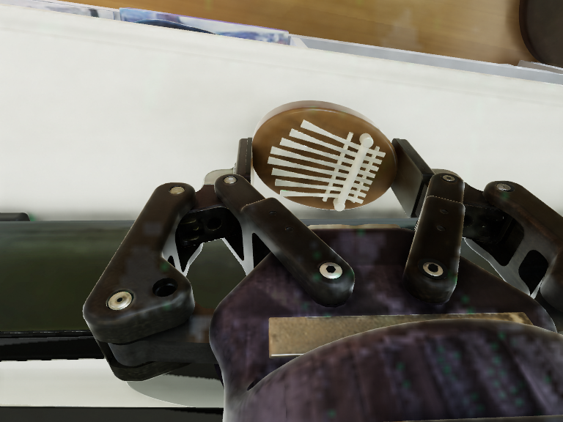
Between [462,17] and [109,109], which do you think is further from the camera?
[462,17]

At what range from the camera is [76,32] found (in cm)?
17.2

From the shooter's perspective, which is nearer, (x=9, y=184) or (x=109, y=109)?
(x=109, y=109)

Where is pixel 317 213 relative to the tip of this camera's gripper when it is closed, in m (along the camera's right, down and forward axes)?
(0.005, 0.033, 0.060)

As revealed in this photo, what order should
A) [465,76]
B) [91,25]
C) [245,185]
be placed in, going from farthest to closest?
[465,76]
[91,25]
[245,185]

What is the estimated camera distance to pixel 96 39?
17.3 centimetres

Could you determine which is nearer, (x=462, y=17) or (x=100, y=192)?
(x=100, y=192)

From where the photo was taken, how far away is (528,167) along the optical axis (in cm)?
22.0

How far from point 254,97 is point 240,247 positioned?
0.331 feet

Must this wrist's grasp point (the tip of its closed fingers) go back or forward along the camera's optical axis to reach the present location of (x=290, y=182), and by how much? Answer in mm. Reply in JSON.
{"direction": "back", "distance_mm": 18}

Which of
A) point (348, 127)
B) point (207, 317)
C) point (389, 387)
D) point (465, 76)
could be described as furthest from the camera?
point (465, 76)

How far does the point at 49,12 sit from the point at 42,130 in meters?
0.063

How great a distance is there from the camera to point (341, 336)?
2.87 inches

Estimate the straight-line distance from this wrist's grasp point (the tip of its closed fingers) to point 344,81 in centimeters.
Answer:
4.6

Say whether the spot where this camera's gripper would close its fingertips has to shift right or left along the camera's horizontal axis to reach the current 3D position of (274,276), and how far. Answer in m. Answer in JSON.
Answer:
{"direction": "left", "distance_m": 0.021}

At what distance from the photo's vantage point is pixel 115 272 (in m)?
0.084

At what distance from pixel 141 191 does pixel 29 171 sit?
2.63 inches

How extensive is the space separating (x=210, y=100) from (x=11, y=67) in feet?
0.339

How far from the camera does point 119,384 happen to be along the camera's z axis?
0.329m

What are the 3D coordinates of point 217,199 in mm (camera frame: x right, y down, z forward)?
(-23, -4, 122)

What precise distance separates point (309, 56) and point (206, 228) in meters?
0.119

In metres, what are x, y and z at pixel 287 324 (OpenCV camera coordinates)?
(0.001, 0.025, 0.075)

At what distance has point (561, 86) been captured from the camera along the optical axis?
0.202 metres

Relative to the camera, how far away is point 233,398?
0.201 ft

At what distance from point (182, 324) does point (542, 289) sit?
9.7 cm

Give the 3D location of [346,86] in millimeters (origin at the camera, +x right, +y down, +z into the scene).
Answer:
(36, -70, 189)

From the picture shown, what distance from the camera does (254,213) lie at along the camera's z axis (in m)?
0.099
